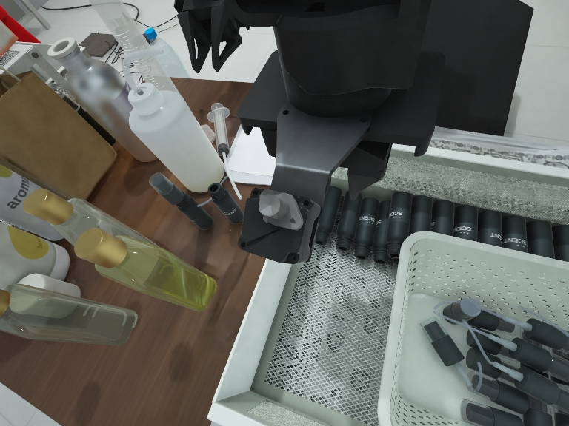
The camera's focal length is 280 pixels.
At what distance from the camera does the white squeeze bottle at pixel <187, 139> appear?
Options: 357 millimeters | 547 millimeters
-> 357 millimeters
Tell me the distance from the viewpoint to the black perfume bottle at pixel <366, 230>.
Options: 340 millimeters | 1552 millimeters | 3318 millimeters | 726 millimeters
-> 340 millimeters
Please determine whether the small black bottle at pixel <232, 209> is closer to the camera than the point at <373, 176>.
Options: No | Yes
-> No
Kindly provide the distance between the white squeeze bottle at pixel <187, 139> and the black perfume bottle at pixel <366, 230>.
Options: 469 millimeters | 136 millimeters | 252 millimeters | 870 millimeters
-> 252 millimeters
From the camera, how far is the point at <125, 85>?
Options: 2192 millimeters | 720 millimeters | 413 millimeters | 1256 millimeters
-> 413 millimeters
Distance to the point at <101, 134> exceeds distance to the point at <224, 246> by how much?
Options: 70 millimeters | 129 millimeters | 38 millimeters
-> 129 millimeters
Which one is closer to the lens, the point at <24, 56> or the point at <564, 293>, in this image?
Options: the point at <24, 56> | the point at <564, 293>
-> the point at <564, 293>
